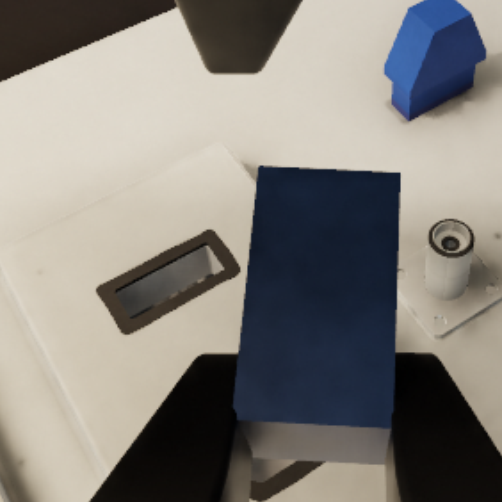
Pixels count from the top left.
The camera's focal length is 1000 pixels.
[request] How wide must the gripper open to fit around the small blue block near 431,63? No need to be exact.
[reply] 2 centimetres.
